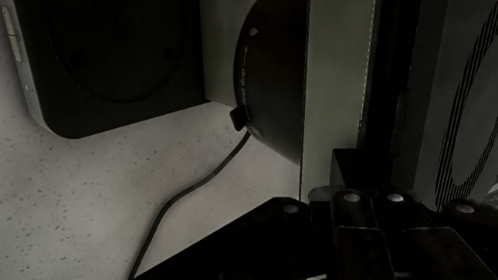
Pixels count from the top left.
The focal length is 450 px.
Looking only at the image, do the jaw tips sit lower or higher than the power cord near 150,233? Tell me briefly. In the image, the jaw tips appear higher than the power cord near 150,233.
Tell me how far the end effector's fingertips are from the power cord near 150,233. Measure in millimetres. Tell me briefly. About 411 millimeters straight-line.
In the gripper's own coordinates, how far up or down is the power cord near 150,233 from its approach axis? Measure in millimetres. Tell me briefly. Move the gripper 224 millimeters down.
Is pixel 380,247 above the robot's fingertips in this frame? No.
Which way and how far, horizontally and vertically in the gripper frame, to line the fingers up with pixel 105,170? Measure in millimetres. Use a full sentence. Move the gripper 198 millimeters to the left and 128 millimeters down.
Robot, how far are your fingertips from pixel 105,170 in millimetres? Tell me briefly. The gap is 363 millimeters.
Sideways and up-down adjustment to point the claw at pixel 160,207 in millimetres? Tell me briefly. It needs 158 millimeters to the left and 201 millimeters down.
